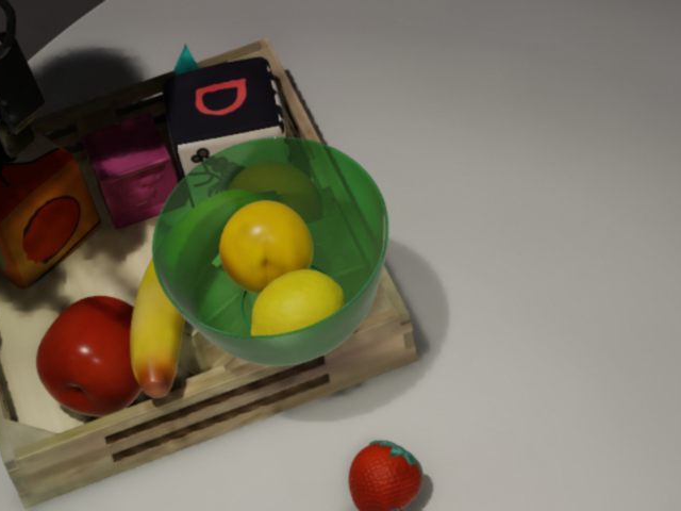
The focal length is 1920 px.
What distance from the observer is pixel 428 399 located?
1287mm

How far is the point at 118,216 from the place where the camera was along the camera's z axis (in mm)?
1414

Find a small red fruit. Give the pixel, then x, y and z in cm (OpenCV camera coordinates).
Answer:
[386,461], at (2.9, 13.0, 120.8)

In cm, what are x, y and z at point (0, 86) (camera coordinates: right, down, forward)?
(-20.9, -10.4, 118.0)

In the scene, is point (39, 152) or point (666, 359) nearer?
point (666, 359)

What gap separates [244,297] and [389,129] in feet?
0.766

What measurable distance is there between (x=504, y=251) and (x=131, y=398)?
28.7cm

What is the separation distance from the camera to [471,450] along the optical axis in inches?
49.42

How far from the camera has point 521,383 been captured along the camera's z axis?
1285 millimetres

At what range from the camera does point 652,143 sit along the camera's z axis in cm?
141.1

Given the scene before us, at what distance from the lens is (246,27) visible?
5.102 feet

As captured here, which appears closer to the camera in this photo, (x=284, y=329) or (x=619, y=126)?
(x=284, y=329)

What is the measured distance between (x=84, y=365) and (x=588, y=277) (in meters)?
0.355

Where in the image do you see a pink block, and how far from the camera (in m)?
[137,176], 1.395 m

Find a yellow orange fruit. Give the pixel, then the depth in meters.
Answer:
[247,247], 1.243 meters

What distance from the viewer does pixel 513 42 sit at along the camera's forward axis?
4.925 ft

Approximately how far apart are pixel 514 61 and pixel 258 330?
374 millimetres

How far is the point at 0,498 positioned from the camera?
50.48 inches

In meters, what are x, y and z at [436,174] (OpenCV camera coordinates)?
(0.071, -0.060, 1.421)

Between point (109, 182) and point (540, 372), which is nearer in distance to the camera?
point (540, 372)
